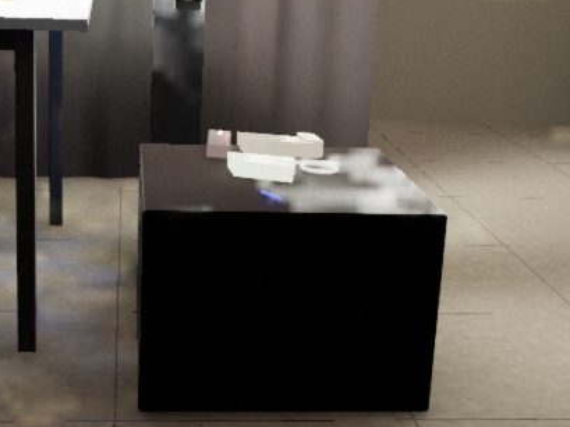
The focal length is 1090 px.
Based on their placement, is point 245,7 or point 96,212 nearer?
point 96,212

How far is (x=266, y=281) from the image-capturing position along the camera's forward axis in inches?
83.25

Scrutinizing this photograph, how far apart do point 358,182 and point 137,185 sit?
5.629 ft

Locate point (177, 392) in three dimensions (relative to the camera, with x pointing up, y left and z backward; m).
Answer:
(-0.358, 0.213, -2.153)

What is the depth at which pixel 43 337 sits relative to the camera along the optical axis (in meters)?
2.50

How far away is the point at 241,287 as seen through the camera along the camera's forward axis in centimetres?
211.1

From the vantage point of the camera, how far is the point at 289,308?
213.6 cm

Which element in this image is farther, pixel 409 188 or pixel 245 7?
pixel 245 7

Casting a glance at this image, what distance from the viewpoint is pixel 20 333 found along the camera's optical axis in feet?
7.86

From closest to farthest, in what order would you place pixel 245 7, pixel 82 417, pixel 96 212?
pixel 82 417
pixel 96 212
pixel 245 7

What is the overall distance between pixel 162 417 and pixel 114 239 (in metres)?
1.20

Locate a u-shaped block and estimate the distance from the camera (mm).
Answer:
(315,149), 2562 mm

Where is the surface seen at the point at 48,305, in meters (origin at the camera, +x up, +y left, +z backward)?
(-0.231, 0.595, -2.702)

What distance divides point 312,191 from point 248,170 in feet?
0.54

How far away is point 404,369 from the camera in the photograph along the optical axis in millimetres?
2206

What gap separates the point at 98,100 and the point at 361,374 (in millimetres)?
2015

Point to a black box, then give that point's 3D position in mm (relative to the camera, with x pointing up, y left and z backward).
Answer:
(257, 335), at (-242, 55, -2143)

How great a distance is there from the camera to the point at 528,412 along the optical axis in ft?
7.45

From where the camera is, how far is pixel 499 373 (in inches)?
96.79
